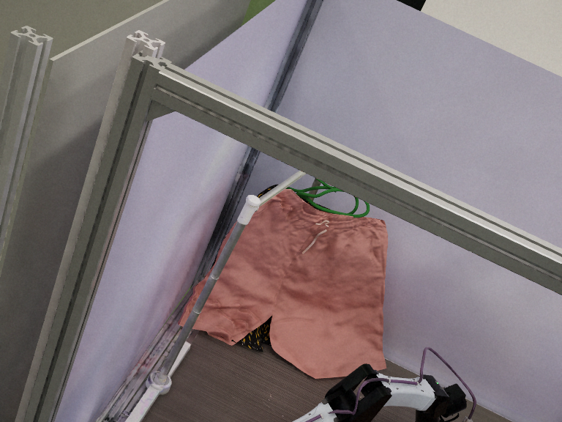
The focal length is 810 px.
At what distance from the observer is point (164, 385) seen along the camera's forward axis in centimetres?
193.4

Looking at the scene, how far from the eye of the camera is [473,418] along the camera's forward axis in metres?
2.29

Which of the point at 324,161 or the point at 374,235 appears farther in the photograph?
the point at 374,235

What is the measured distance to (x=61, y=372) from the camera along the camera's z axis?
1274 mm

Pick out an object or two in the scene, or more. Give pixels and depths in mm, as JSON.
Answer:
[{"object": "clothes rack", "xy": [157, 382], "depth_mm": 1927}, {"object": "green clothes hanger", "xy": [331, 190], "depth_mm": 1959}]

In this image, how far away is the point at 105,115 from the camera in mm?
1086

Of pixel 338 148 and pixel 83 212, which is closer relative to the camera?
pixel 338 148

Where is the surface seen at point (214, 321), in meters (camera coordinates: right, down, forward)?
(-0.175, 0.294, 2.156)

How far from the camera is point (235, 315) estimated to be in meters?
2.18

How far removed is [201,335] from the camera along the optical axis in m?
2.16

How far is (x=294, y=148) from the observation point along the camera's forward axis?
100.4 cm

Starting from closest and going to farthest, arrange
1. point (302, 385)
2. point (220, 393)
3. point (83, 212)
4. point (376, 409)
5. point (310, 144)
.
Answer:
point (310, 144) → point (83, 212) → point (376, 409) → point (220, 393) → point (302, 385)

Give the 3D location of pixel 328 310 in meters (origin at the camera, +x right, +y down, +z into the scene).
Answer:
(0.128, 0.270, 2.215)

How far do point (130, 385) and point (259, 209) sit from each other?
0.54 meters

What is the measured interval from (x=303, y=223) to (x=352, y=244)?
0.14 m

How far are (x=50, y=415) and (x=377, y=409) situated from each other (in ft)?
2.30

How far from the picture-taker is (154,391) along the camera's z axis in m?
1.91

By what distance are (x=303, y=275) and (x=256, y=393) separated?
1.061ft
